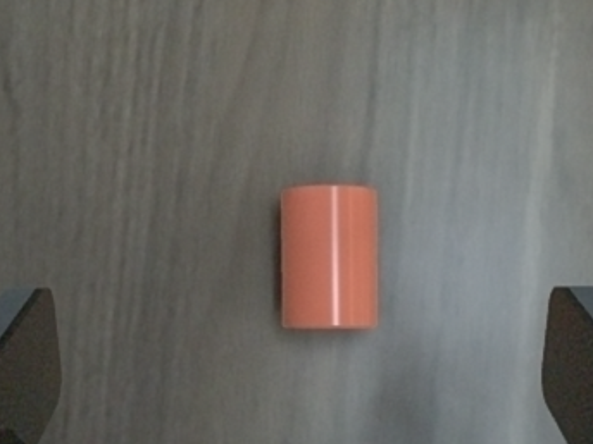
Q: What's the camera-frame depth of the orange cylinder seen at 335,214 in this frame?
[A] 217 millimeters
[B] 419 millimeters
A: [A] 217 millimeters
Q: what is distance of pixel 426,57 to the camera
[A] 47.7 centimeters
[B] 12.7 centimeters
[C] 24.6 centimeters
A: [C] 24.6 centimeters
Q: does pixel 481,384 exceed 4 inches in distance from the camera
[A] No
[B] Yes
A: [B] Yes
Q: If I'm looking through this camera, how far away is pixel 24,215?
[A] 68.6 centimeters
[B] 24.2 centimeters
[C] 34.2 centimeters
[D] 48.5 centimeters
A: [B] 24.2 centimeters
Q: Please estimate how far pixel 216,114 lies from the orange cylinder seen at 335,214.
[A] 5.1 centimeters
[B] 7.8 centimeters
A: [A] 5.1 centimeters
